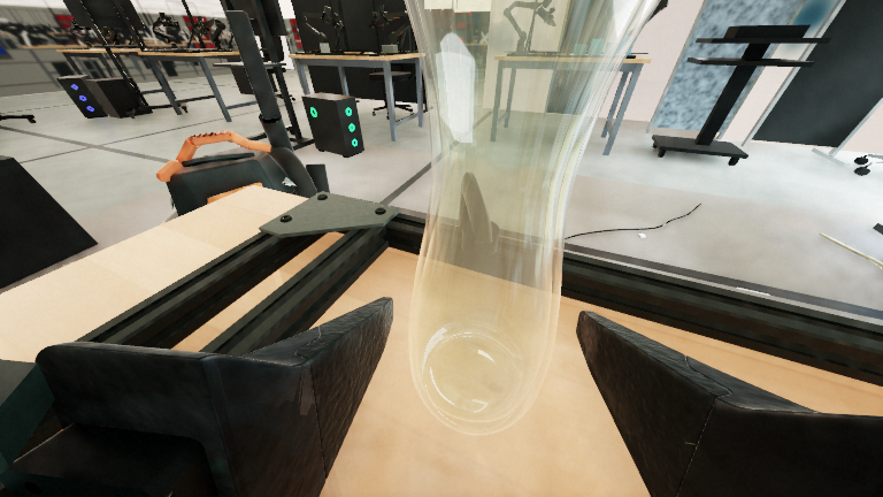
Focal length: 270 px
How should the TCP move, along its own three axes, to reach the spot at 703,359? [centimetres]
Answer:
10.8 centimetres right; 3.1 centimetres down; 2.4 centimetres forward
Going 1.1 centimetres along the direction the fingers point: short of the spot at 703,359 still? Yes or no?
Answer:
Yes
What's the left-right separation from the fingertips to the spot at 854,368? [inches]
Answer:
6.5 inches right
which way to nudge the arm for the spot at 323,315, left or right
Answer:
Left
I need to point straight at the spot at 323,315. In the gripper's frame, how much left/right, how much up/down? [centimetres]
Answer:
8.6 centimetres left; 2.2 centimetres down
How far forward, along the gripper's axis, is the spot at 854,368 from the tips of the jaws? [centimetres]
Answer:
Roughly 1.9 centimetres
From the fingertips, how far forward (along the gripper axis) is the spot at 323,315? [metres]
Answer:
Roughly 0.030 metres
